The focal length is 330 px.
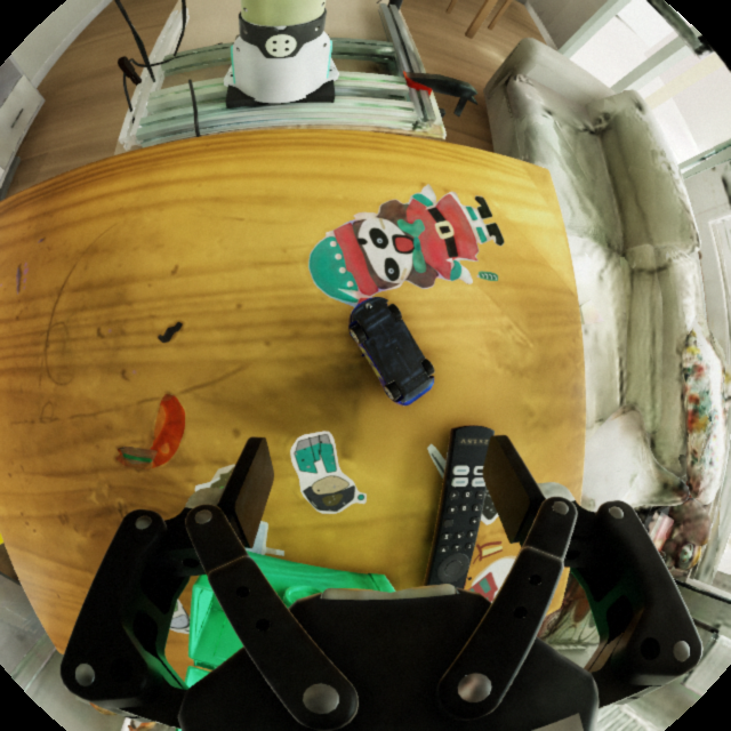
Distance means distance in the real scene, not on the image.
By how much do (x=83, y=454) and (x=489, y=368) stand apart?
32.2 centimetres

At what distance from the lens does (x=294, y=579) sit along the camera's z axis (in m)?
0.18

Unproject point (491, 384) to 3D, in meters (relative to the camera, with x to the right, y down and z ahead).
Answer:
(0.098, 0.015, 0.240)

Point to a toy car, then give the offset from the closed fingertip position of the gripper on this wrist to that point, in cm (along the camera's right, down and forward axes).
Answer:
(379, 340), offset (0.3, -4.5, 6.7)

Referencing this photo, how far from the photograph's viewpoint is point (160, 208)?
0.19 m

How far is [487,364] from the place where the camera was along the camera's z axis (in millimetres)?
239

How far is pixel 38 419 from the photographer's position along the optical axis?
0.538ft

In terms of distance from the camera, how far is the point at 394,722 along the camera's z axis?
3.1cm

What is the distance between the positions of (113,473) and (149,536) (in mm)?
176

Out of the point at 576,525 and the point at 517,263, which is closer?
the point at 576,525

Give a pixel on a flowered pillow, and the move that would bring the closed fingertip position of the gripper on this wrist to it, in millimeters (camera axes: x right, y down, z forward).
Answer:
(701,462), offset (1109, 289, 495)

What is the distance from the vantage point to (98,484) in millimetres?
176

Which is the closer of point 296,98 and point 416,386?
point 416,386

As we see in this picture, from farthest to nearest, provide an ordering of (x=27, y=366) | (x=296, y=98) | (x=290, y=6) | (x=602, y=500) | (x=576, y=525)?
(x=602, y=500)
(x=296, y=98)
(x=290, y=6)
(x=27, y=366)
(x=576, y=525)

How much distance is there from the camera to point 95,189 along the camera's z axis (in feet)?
0.57

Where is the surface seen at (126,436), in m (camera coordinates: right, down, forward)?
(-0.169, 0.051, 0.183)

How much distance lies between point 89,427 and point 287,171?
0.24 meters

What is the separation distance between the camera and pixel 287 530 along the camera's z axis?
0.21 meters

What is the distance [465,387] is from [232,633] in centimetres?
25.9
